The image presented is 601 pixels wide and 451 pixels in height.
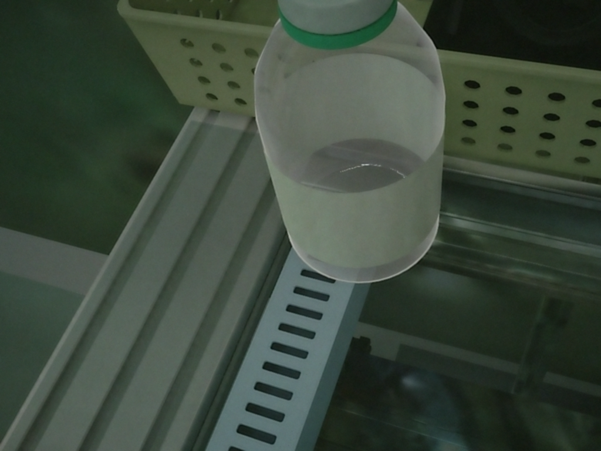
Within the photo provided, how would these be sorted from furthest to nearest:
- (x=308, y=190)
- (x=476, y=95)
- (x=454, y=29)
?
(x=454, y=29) > (x=476, y=95) > (x=308, y=190)

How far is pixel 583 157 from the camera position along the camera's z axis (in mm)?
374

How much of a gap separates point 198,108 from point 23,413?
0.211m

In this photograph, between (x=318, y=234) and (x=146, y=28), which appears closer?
(x=318, y=234)

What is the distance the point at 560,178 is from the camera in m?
0.374

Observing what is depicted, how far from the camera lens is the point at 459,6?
0.370 metres

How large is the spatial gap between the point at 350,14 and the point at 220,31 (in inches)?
5.71

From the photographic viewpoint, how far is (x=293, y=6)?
235mm

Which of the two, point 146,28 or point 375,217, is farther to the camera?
point 146,28

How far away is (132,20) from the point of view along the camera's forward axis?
38.3 cm

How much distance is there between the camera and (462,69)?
0.329 m

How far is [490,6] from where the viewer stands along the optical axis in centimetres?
38.5

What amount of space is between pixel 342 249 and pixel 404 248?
0.102ft

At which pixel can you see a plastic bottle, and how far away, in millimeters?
(376,163), 269 millimeters

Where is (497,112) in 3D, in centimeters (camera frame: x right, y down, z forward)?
(10.1, -5.8, 34.8)

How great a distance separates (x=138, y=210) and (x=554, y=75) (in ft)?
0.783

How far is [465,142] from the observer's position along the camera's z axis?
0.383m

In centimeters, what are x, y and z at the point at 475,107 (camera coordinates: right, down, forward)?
(9.7, -6.5, 37.6)
